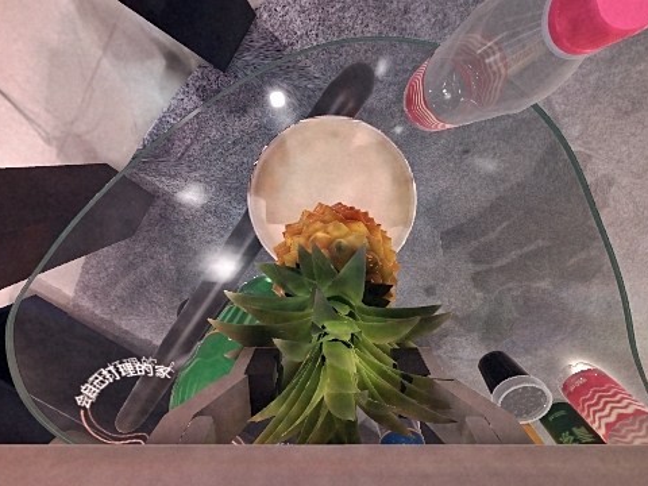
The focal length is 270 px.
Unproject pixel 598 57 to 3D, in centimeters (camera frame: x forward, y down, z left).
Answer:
(58.5, -41.3, -61.5)

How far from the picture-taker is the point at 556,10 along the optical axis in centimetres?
10.1

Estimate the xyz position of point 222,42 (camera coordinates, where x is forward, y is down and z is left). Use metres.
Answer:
(0.556, -0.407, 0.205)

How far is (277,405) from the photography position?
3.41 inches

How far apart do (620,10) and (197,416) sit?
0.18 m

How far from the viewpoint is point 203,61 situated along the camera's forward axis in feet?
2.07

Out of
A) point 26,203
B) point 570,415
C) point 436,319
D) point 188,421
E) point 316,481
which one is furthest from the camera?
point 26,203

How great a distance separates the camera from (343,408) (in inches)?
2.95

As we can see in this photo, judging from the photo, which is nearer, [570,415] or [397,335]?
[397,335]

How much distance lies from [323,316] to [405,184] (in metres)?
0.26

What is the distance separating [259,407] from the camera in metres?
0.09

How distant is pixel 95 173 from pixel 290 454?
0.82 metres

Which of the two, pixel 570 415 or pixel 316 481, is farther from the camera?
pixel 570 415

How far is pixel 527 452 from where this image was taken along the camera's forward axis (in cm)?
5.4

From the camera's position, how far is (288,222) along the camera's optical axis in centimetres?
34.4

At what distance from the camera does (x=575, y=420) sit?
0.38 meters

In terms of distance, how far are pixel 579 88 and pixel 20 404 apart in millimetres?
1522
